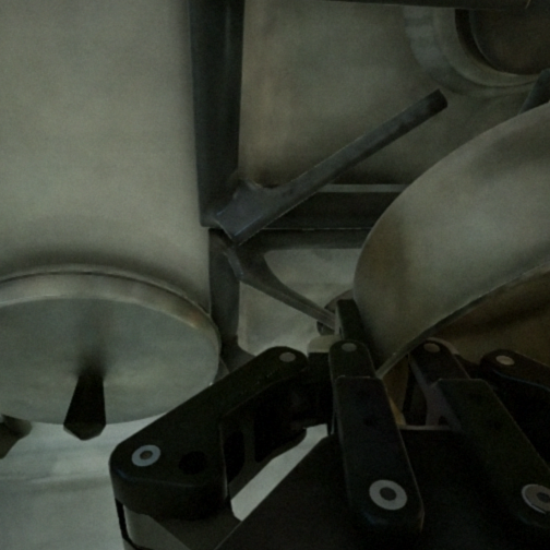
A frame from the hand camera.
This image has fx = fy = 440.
(1) Say how far the burner grate seen at x=307, y=194 is from the silver pot lid seen at x=104, y=362.
Solution: 15.6 cm
(2) depth of the silver pot lid seen at x=104, y=362
Solution: 25.4 cm
(3) Answer this for the image: pixel x=274, y=277 closer to the camera than the burner grate seen at x=307, y=194? Return a boolean.
Solution: false
(4) How far back from the lens is pixel x=229, y=302?
Solution: 27.1 cm
(5) Report the point-to-point distance between pixel x=229, y=302 and pixel x=336, y=34.
Solution: 15.5 cm
(6) Estimate the distance between the camera and pixel x=548, y=215.
Solution: 10.2 cm
